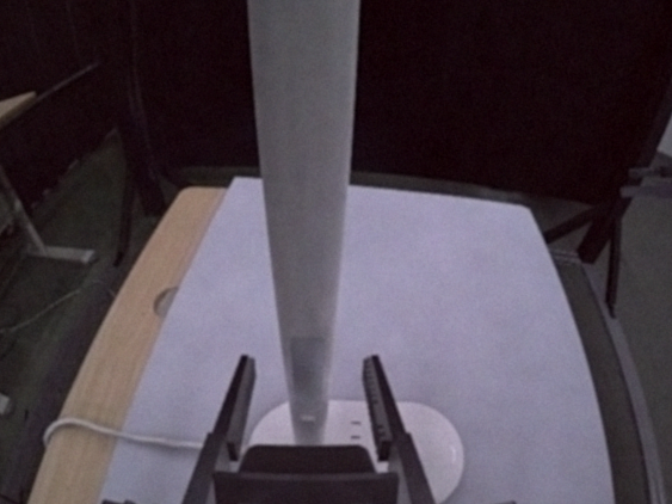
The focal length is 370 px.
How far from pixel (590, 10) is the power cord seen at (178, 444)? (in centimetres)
147.0

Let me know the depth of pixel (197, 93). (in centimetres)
117.4

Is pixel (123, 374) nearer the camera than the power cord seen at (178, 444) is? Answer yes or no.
No.

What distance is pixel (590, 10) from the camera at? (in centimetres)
81.1

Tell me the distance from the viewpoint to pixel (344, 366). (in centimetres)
35.0

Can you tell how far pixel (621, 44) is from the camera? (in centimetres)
85.9

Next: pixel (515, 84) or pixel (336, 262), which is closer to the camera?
pixel (336, 262)

